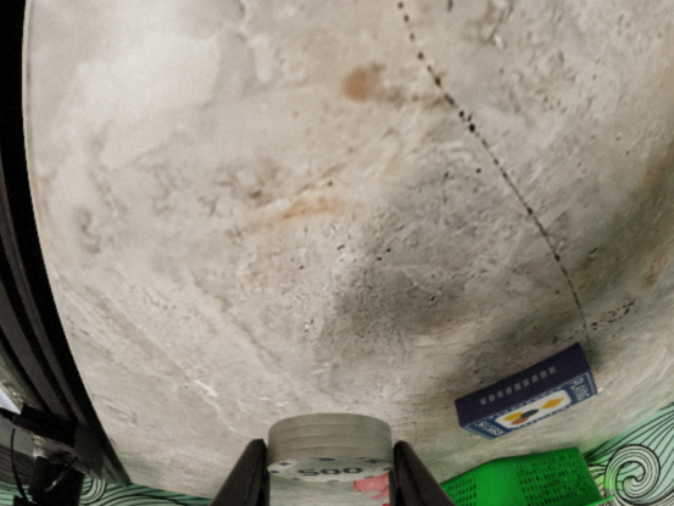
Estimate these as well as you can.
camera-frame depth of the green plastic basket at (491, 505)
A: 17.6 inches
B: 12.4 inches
B
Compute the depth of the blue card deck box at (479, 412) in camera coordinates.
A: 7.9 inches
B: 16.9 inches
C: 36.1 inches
A
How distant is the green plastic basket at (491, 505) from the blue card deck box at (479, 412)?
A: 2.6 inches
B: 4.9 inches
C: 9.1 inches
C
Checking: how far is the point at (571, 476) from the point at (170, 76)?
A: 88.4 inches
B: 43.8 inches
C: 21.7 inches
C
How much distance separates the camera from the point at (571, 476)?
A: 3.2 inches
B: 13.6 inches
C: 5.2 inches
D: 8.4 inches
B
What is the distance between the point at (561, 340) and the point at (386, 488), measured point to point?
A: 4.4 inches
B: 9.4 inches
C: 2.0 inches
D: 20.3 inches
B
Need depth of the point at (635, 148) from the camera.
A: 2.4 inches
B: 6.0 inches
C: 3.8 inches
C
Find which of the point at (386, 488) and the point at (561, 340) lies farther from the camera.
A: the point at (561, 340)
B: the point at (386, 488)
B
